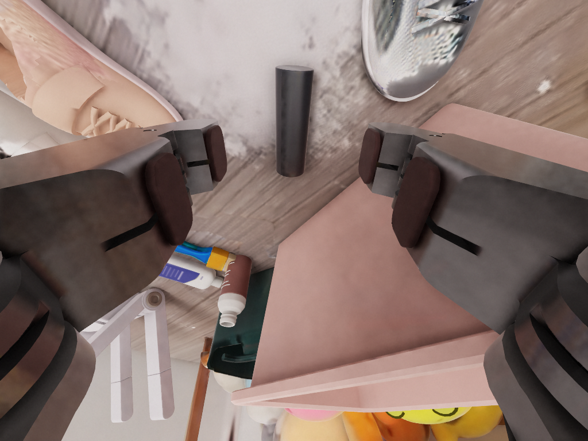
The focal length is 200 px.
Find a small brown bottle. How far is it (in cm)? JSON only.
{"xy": [237, 274], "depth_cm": 31.3}
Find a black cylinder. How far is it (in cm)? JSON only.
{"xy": [291, 108], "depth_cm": 16.3}
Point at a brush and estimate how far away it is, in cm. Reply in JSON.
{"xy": [212, 258], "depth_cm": 32.7}
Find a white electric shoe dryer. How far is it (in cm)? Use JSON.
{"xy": [158, 382], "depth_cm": 36.1}
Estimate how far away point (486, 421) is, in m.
0.36
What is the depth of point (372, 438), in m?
0.39
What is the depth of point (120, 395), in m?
0.40
